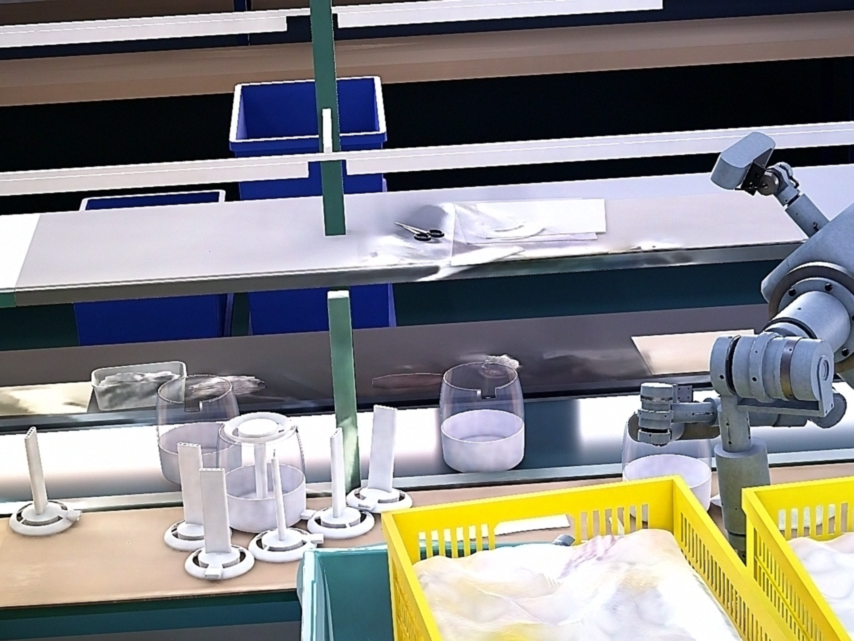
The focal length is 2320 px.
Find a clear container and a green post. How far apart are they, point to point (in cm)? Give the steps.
Clear container: pixel (467, 424), depth ≈ 422.6 cm
Green post: pixel (341, 324), depth ≈ 406.8 cm
Offset across the image ≈ 28.9 cm
Depth offset = 422.6 - 406.8 = 15.8 cm
Total distance = √(offset across the image² + depth offset²) = √(28.9² + 15.8²) = 32.9 cm
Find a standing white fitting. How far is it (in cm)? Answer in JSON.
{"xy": [377, 489], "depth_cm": 413.4}
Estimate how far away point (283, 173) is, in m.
3.955
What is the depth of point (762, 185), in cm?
349.8
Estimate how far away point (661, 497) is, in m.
3.193
